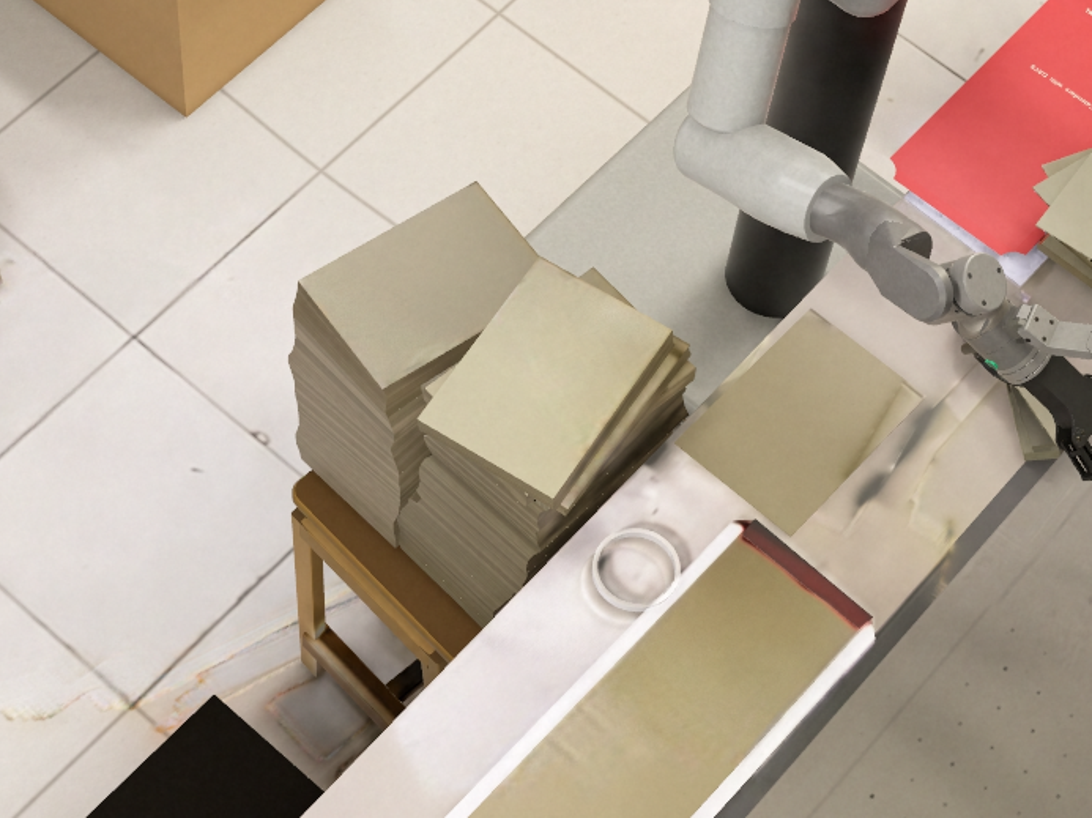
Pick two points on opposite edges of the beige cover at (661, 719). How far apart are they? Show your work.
Real size ≈ 18.9 cm
Endpoints: (598, 658), (736, 791)
Apparent size = sqrt((736 - 598)^2 + (791 - 658)^2) = 192 px
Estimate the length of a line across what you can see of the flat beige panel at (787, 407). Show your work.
Real size ≈ 15.8 cm
Endpoints: (748, 369), (853, 471)
Apparent size = sqrt((853 - 748)^2 + (471 - 369)^2) = 146 px
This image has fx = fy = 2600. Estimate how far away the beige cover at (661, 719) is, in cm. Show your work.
Distance from the camera = focal length * real size / apparent size = 2600 * 18.9 / 192 = 255.9 cm
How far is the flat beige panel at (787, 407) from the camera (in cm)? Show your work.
Distance from the camera = focal length * real size / apparent size = 2600 * 15.8 / 146 = 281.4 cm
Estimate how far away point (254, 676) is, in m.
3.448
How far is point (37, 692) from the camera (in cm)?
342.1
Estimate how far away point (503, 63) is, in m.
3.975
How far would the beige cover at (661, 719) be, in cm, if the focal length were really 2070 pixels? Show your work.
Distance from the camera = focal length * real size / apparent size = 2070 * 18.9 / 192 = 203.8 cm
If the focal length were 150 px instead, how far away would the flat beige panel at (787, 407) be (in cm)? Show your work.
Distance from the camera = focal length * real size / apparent size = 150 * 15.8 / 146 = 16.2 cm
